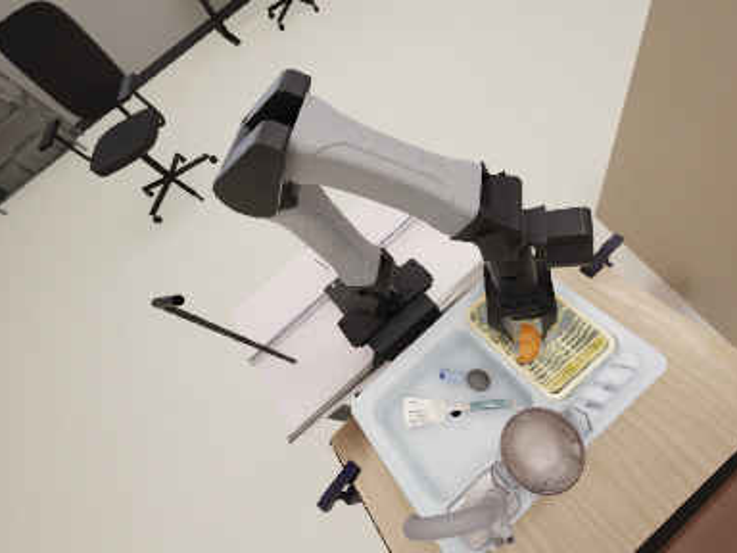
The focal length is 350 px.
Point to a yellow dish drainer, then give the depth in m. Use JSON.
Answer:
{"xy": [563, 375], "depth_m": 0.506}

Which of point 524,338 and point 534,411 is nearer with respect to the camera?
point 534,411

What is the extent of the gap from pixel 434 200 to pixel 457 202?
2.2 centimetres

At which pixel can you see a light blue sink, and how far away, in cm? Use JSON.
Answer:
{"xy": [421, 456], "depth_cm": 56.1}

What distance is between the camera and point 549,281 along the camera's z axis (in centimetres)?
48.1

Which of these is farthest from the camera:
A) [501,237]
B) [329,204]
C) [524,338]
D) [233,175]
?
[524,338]

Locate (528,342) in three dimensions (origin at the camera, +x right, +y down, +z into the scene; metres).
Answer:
(0.243, 0.100, 0.515)

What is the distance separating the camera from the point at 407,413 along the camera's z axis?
0.584 m

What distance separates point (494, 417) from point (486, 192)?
14.76 inches

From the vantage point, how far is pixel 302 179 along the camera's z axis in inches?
12.97

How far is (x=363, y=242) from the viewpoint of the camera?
49.9cm

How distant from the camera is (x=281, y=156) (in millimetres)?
286

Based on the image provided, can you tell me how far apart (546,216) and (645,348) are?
10.20 inches

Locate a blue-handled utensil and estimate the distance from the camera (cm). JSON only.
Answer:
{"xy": [482, 377], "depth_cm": 57.2}

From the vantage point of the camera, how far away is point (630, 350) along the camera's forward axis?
446mm

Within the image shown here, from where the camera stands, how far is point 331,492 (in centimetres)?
58.1

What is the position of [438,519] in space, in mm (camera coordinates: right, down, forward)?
(63, 217, 309)

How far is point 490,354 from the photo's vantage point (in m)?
0.533

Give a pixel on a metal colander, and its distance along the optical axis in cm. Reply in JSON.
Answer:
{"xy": [538, 434], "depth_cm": 45.3}

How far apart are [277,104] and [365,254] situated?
234 mm

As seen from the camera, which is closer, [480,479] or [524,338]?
[480,479]

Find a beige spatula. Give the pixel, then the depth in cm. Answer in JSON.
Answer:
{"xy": [436, 406], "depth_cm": 58.3}
